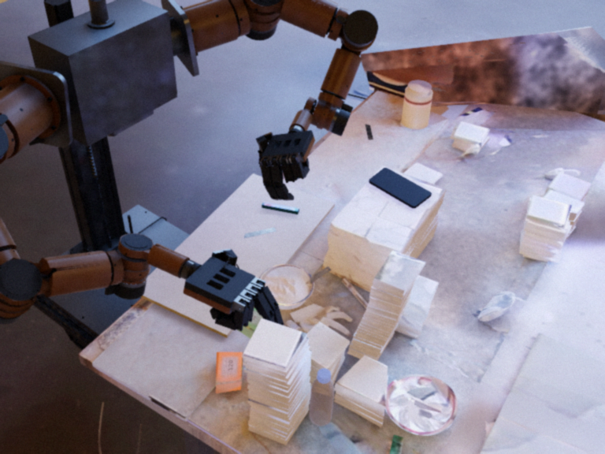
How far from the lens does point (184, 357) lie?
1.686m

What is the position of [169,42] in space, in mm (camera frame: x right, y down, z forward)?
(-370, -514, 1895)

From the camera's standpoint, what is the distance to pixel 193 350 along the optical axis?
67.06 inches

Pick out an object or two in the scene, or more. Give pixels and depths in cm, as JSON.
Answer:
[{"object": "cream bottle", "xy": [416, 120], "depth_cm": 245.6}]

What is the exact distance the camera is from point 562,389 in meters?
1.633

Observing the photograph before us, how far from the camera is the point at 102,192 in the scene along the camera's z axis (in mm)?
2342

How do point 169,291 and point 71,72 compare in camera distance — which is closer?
point 71,72

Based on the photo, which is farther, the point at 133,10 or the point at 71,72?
the point at 133,10

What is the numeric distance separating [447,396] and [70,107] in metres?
1.187

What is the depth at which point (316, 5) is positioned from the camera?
1.969 m

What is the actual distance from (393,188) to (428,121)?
659mm

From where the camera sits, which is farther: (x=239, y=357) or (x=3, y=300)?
(x=239, y=357)

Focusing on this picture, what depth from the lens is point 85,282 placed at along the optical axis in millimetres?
1492

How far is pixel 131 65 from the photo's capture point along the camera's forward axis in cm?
181.8

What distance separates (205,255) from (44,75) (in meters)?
0.641

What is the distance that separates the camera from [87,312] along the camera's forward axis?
2.295 m

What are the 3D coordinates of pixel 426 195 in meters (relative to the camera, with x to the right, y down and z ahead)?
(0.348, -0.087, 1.907)

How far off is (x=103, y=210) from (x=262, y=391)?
1.152m
